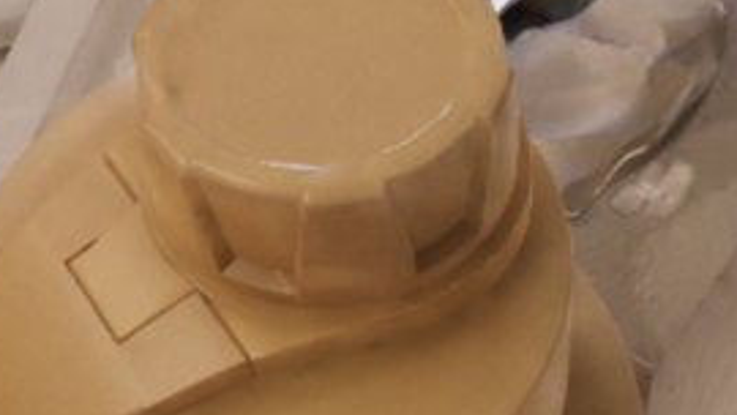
**The spot at 241,225 — depth? A rough figure will do.**
~0.14 m.

**Is it the spot at 135,165 or the spot at 36,17 that's closer to the camera?**
The spot at 135,165.

**Tell me the distance from the camera to the spot at 50,143. A rough figure will do.**
~0.17 m.

**Would the spot at 640,83 be more than 0.43 m from the camera in this shot? True or false?**
False.

